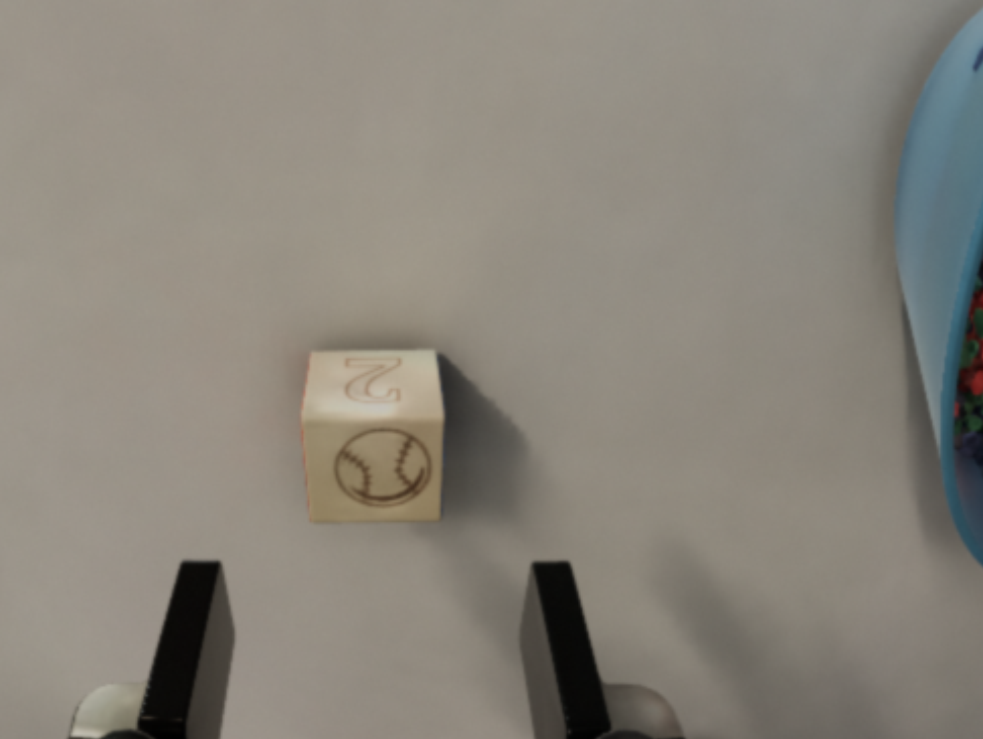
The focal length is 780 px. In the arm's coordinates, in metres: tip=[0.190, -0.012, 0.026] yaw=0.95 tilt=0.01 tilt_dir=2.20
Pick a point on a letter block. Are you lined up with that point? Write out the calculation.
Letter block: pixel (365, 412)
Going straight down, the gripper lands at: (377, 477)
Error right in the picture ~ -0.002 m
Error up in the picture ~ 0.015 m
Picture right, in the arm's axes = (cos(yaw), sin(yaw)) = (cos(0.95), sin(0.95)) = (0.582, 0.813)
Picture up, in the arm's axes = (-sin(yaw), cos(yaw)) = (-0.813, 0.582)
Move = error right * picture right + error up * picture up = -0.002 * (0.582, 0.813) + 0.015 * (-0.813, 0.582) = (-0.013, 0.007) m
Goal = tip + move = (0.190, -0.012) + (-0.013, 0.007) = (0.177, -0.005) m
Distance to move = sqrt((-0.013)**2 + 0.007**2) = 0.015 m
Lined up (within 0.02 m)? 0.015 < 0.02, so yes
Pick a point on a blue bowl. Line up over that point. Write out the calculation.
Blue bowl: pixel (957, 215)
Going straight down, the gripper lands at: (377, 477)
Error right in the picture ~ 0.103 m
Error up in the picture ~ 0.075 m
Picture right, in the arm's axes = (cos(yaw), sin(yaw)) = (cos(0.95), sin(0.95)) = (0.582, 0.813)
Picture up, in the arm's axes = (-sin(yaw), cos(yaw)) = (-0.813, 0.582)
Move = error right * picture right + error up * picture up = 0.103 * (0.582, 0.813) + 0.075 * (-0.813, 0.582) = (-0.001, 0.127) m
Goal = tip + move = (0.190, -0.012) + (-0.001, 0.127) = (0.189, 0.115) m
Distance to move = sqrt((-0.001)**2 + 0.127**2) = 0.127 m
Lined up to begin with (within 0.02 m)? 0.127 >= 0.02, so no
